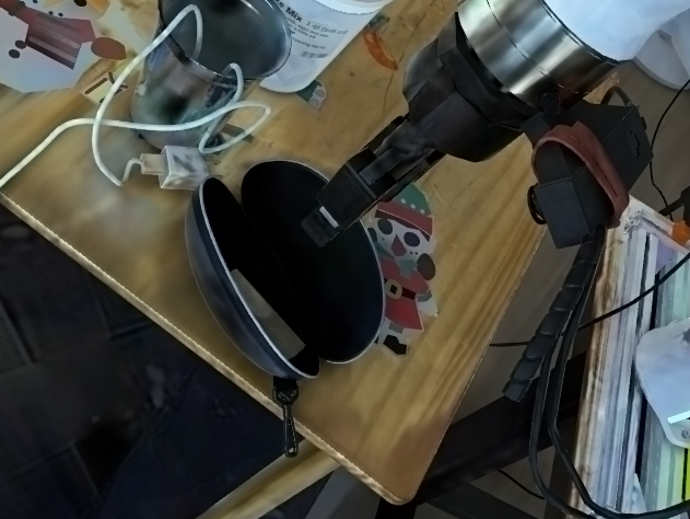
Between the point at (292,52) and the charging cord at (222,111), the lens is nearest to the charging cord at (222,111).
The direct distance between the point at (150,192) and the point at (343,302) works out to 6.5 in.
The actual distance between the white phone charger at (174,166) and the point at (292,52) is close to 5.5 in.
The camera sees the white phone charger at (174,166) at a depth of 25.9 in.
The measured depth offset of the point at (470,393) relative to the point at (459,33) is 56.6 in.
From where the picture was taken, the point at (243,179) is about 26.9 in away.
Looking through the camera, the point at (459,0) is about 18.4 in away.
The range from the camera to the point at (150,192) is 26.4 in.
